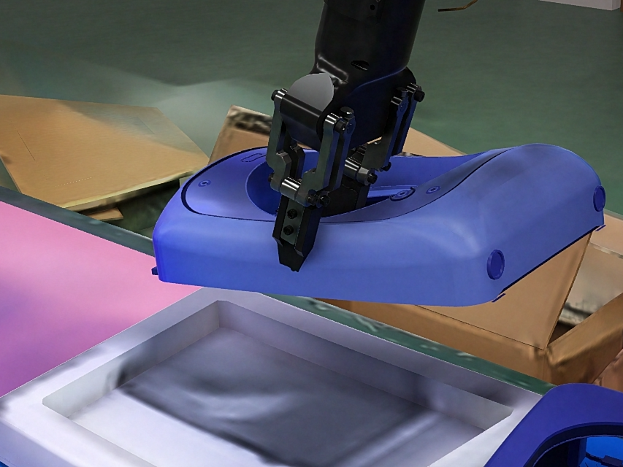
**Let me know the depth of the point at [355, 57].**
About 633 millimetres.

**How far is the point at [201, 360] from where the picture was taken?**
Somewhere near 1007 millimetres.

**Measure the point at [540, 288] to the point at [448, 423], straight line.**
Estimated: 674 millimetres.

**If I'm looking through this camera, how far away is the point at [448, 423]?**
Roughly 906 millimetres.

